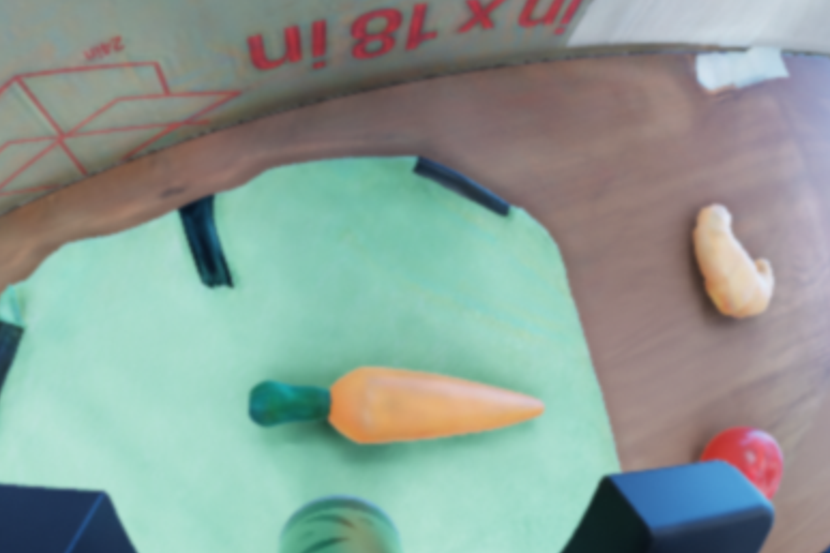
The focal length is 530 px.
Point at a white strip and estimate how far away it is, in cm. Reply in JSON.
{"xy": [738, 65], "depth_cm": 22.6}
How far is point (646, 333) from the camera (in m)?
0.225
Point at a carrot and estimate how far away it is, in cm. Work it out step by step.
Pixel: (359, 408)
Edges: (396, 368), (396, 441)
Apparent size = 441 - 368 = 73 px
True size ≈ 2.7 cm
Distance = focal length × true size / apparent size = 530 × 2.7 / 73 = 19.6 cm
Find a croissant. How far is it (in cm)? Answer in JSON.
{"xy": [717, 243], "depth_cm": 20.9}
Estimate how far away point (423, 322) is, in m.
0.217
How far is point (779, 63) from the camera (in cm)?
22.9
